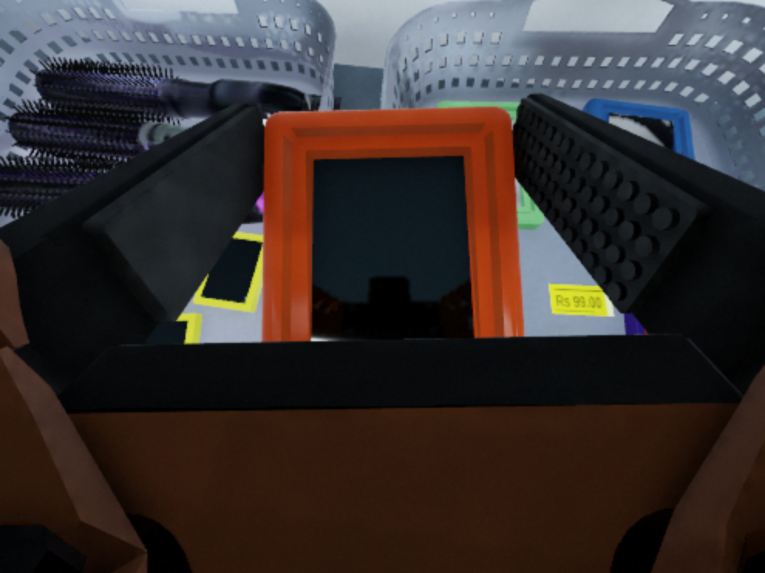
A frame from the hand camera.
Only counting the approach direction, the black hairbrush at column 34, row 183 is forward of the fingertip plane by 75 millimetres.
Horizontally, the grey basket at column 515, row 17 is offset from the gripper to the right.
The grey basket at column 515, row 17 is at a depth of 197 millimetres.
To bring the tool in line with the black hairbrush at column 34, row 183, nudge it left.
